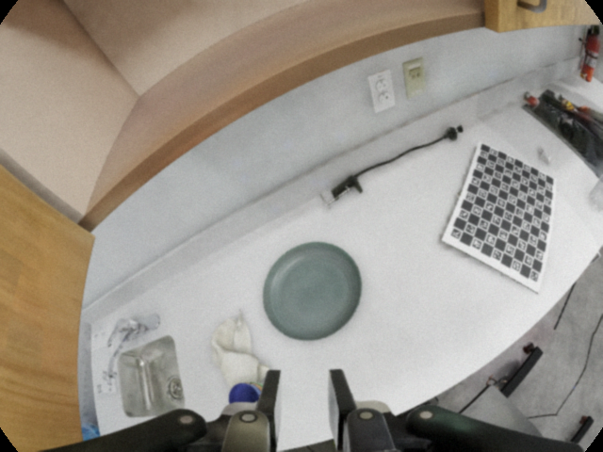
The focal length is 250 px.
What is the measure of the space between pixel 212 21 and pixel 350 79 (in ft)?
1.081

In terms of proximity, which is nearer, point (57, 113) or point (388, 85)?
point (57, 113)

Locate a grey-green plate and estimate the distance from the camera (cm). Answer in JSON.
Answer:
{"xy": [309, 274], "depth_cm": 62.7}

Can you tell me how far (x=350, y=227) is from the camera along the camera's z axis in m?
0.663

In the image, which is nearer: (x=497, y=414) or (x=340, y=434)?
(x=340, y=434)

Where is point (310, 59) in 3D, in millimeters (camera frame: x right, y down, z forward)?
(6, -120, 153)

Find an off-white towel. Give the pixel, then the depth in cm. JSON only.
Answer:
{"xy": [226, 350], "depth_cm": 55.1}

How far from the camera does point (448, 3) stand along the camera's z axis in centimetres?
16.2

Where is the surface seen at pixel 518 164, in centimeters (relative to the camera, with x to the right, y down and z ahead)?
(65.3, -18.6, 53.6)

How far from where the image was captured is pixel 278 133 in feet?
1.832

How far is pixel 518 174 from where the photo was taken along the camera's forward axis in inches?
20.59

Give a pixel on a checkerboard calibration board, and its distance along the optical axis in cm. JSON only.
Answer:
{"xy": [504, 217], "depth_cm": 49.2}

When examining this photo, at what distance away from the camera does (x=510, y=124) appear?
0.624 meters

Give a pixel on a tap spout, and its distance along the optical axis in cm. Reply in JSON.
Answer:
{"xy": [135, 328], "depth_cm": 70.4}

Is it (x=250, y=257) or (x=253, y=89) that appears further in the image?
(x=250, y=257)

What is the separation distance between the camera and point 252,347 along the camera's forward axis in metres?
0.583

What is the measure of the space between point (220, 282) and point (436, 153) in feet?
2.555

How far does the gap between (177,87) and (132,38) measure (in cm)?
20.7

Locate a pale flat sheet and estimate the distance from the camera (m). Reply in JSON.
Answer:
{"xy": [99, 374], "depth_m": 0.696}

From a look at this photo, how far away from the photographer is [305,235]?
2.292ft

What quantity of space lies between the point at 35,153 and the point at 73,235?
90 mm

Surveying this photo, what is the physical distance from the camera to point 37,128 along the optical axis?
0.128 m

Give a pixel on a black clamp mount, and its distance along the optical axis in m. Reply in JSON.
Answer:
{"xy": [350, 182], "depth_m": 0.709}
